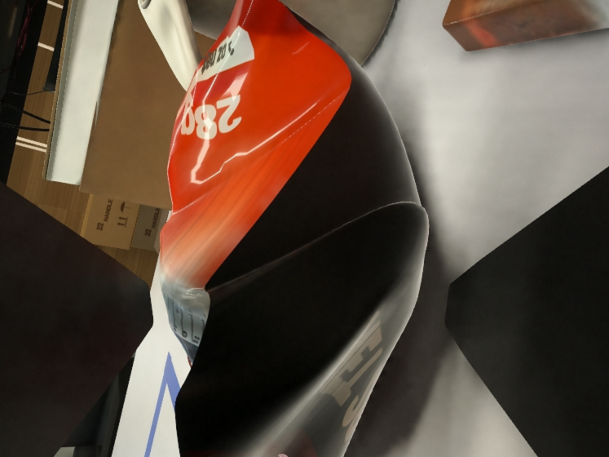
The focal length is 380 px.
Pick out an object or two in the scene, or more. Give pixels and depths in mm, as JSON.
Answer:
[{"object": "snack bag", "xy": [300, 186], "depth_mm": 98}]

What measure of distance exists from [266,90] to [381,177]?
47 millimetres

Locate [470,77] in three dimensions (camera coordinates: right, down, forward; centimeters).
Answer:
(5.6, -5.1, 13.0)

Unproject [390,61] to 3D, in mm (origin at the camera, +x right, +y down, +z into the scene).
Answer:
(39, -75, 173)

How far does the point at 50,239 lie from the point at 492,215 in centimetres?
10.8

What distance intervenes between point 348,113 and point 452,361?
8.0 centimetres

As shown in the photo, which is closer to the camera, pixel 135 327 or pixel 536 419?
pixel 536 419

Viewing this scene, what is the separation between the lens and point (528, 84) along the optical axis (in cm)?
11.1

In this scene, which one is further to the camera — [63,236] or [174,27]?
[174,27]

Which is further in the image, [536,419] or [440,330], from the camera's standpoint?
[440,330]

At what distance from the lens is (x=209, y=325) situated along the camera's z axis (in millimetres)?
67

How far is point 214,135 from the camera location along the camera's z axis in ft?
0.419

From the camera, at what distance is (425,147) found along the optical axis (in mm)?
142

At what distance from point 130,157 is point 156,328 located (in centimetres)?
25.6

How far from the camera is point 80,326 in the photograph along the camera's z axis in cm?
6.8

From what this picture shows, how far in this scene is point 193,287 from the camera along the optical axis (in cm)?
8.0

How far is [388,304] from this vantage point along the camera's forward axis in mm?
85

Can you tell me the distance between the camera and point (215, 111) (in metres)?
0.128
